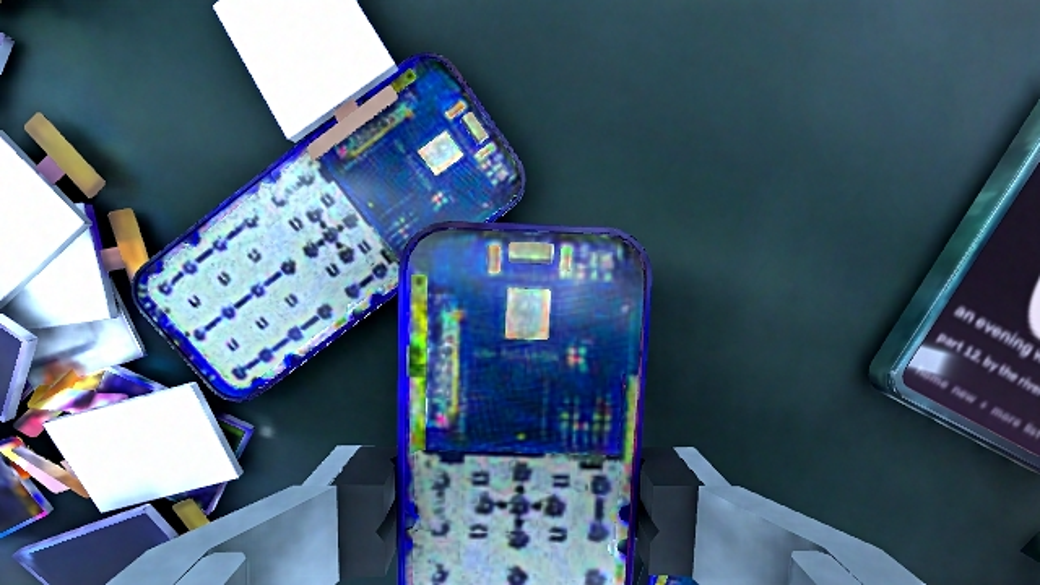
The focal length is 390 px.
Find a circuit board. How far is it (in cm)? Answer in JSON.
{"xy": [285, 307], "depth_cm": 11.3}
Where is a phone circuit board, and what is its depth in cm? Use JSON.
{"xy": [520, 309], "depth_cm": 7.4}
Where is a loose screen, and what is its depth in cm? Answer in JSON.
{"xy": [174, 433], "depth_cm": 11.8}
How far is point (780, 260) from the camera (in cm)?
12.5
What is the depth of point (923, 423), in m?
0.134
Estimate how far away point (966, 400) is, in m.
0.123
